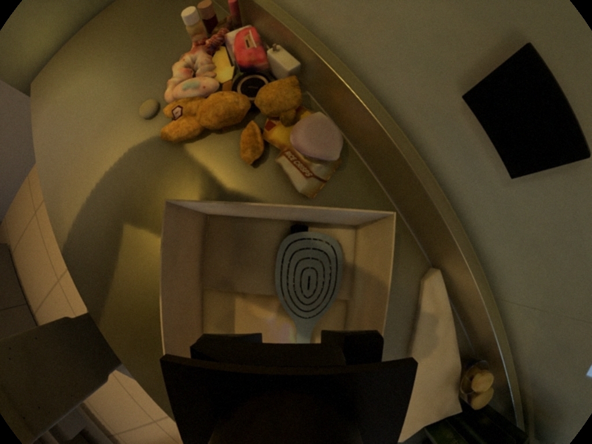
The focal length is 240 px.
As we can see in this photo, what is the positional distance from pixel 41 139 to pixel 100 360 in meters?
0.57

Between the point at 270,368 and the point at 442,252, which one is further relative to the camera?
the point at 442,252

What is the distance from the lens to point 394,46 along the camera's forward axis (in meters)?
0.19

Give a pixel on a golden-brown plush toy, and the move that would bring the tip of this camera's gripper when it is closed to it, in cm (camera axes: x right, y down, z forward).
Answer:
(204, 111), offset (-13.1, -25.6, 14.0)

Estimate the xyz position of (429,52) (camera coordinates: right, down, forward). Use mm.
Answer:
(121, -153, 158)

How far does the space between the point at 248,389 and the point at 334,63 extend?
334 mm

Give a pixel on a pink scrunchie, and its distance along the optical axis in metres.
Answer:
(196, 62), 0.334 metres

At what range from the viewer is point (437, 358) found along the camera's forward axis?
1.048 feet

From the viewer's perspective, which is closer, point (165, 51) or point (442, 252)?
point (442, 252)

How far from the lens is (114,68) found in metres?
0.35

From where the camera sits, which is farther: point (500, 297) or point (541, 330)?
point (500, 297)

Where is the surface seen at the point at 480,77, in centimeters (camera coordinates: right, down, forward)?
(14.9, -11.7, 13.1)

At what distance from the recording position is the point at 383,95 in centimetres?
26.1

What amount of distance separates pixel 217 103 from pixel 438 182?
325 mm

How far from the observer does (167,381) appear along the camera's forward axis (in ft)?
0.25

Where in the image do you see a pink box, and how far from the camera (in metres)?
(247,56), 0.316 metres

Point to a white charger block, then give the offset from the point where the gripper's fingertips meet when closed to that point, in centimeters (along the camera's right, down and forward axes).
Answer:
(281, 62), offset (-1.8, -32.6, 12.7)

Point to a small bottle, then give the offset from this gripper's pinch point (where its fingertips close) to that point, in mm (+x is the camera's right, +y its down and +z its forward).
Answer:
[199, 33], offset (-170, -431, 146)

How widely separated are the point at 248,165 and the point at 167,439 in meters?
1.99

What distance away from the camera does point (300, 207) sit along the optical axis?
210 millimetres

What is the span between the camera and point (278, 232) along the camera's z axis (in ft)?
1.04

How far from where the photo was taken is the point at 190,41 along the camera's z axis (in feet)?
1.18

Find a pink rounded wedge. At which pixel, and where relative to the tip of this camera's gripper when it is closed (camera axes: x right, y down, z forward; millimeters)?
(309,132), offset (21, -214, 139)
